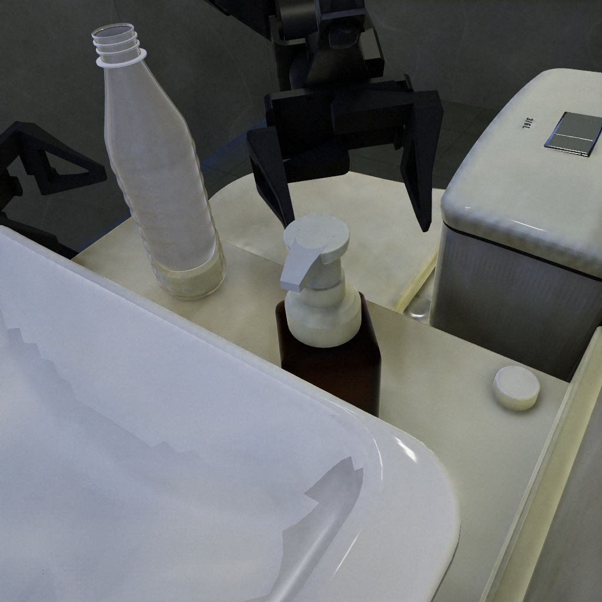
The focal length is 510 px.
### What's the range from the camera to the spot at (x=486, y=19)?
1.75 m

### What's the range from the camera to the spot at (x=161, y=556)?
0.28 m

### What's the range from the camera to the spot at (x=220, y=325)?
0.45 m

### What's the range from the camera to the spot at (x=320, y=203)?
0.92 m

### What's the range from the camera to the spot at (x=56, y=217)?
1.46 m

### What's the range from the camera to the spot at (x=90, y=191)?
1.52 m

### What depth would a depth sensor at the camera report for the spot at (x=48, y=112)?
1.34 m

